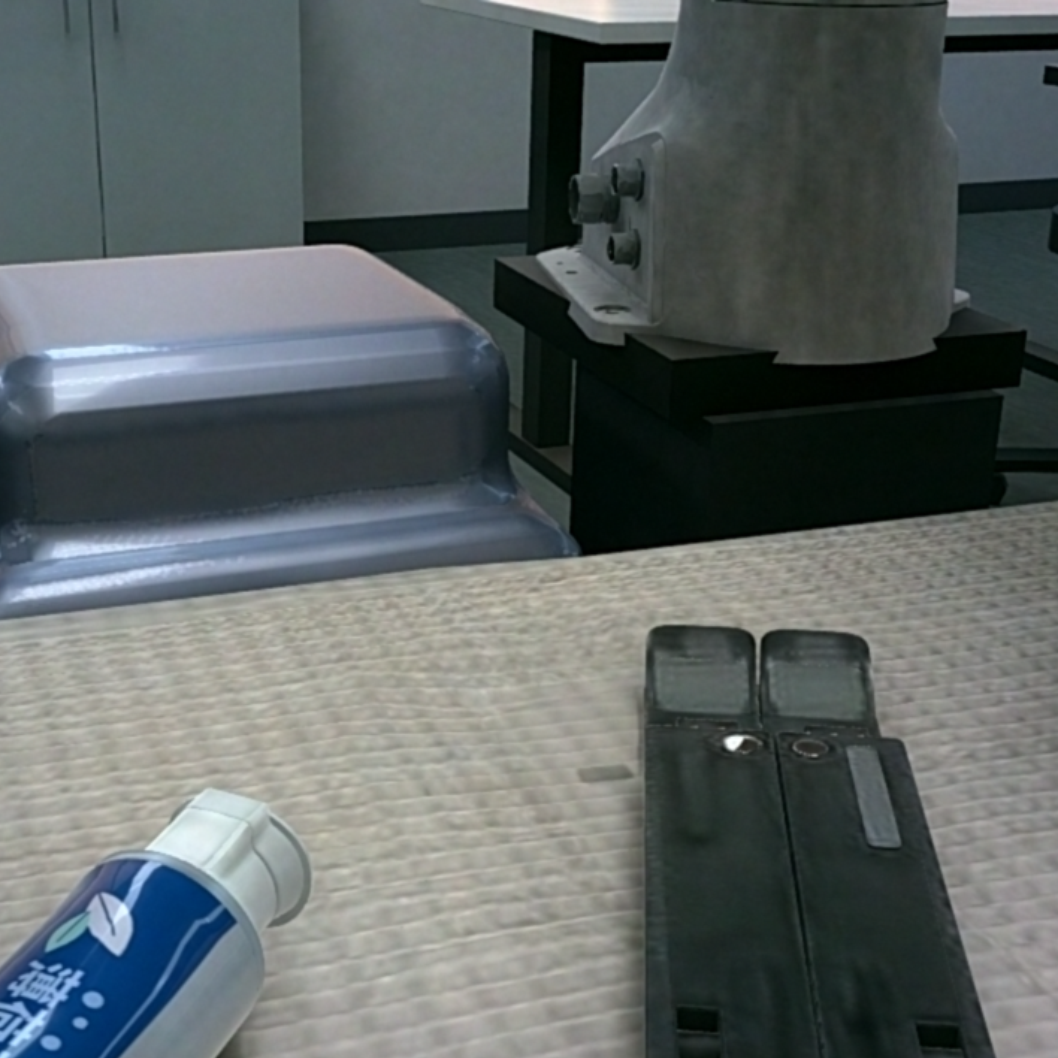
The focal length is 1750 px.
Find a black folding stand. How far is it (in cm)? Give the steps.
Location: (789, 912)
Edges: (644, 886), (945, 885)
Span in pixels = √((945 - 644)² + (886 - 885)²) = 301 px
Physical span ≈ 6.1 cm
Depth = focal length · physical span / span in pixels = 1750 · 6.1 / 301 = 35.5 cm
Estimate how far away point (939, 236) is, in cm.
74.9
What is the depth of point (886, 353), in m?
0.726
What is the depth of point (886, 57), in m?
0.694
